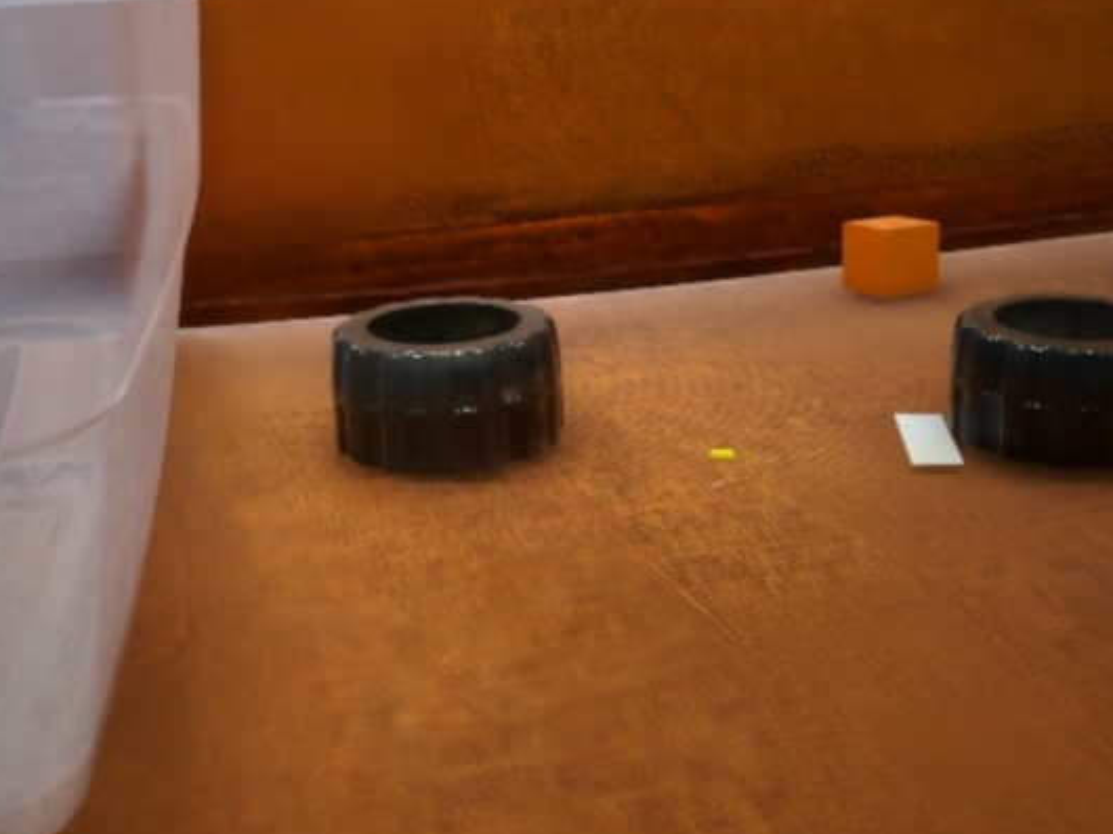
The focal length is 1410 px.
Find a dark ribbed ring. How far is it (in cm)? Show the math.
Location: (442, 358)
Endpoints: (331, 392), (560, 379)
Size in pixels = √((560 - 331)² + (392 - 379)²) = 229 px
Physical size ≈ 5.9 cm
Depth = focal length × physical size / size in pixels = 1410 × 5.9 / 229 = 36.3 cm
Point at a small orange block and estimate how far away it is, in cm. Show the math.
Location: (908, 253)
Endpoints: (842, 257), (938, 257)
Size in pixels = 938 - 842 = 96 px
Physical size ≈ 3.5 cm
Depth = focal length × physical size / size in pixels = 1410 × 3.5 / 96 = 51.4 cm
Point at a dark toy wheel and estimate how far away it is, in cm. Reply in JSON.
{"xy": [1076, 358], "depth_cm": 34.0}
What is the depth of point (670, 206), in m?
0.567
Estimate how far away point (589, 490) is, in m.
0.345
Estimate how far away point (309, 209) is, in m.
0.524
